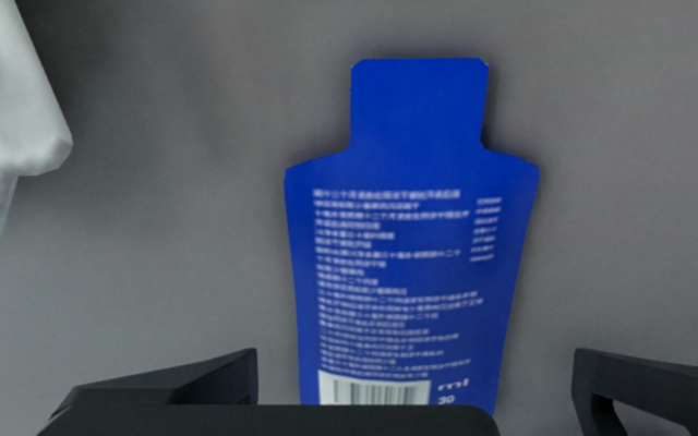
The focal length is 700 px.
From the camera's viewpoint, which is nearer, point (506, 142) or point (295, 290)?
point (506, 142)

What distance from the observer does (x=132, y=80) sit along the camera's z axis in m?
0.168

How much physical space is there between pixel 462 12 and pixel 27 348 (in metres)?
0.170

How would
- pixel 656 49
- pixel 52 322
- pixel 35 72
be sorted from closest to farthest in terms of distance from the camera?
pixel 35 72 → pixel 656 49 → pixel 52 322

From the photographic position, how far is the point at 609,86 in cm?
16.9

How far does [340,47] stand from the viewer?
0.534 feet

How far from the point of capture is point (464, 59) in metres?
0.158

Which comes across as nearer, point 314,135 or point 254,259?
point 314,135

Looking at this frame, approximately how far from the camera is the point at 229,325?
220 mm

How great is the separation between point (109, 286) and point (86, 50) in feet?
0.248

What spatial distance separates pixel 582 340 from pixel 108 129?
156 millimetres

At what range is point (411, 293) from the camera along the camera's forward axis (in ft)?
0.654

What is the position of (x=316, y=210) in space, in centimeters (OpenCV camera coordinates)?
(-0.8, -0.2, 18.5)

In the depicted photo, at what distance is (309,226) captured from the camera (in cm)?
18.9

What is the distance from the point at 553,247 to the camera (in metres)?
0.201

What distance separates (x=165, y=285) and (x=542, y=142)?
115mm

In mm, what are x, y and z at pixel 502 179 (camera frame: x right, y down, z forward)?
(39, -10, 180)

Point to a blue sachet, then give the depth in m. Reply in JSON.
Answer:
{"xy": [408, 238], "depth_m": 0.188}
